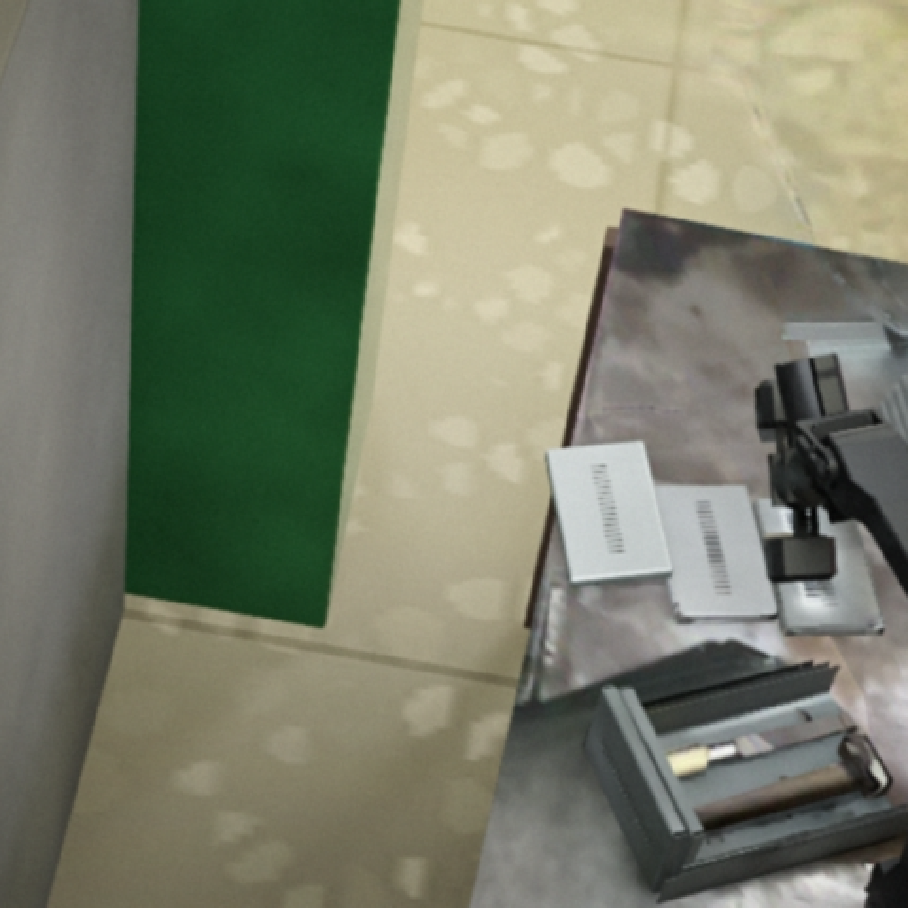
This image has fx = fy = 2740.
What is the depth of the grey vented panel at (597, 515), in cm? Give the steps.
True span ≈ 10.6 cm
Edges: (558, 524), (657, 504)
Span in the image = √((657 − 558)² + (524 − 504)²) = 101 px
Depth = focal length × true span / span in the image = 2740 × 10.6 / 101 = 287.6 cm
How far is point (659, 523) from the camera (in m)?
2.816
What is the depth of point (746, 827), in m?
2.619
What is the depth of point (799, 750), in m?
2.682
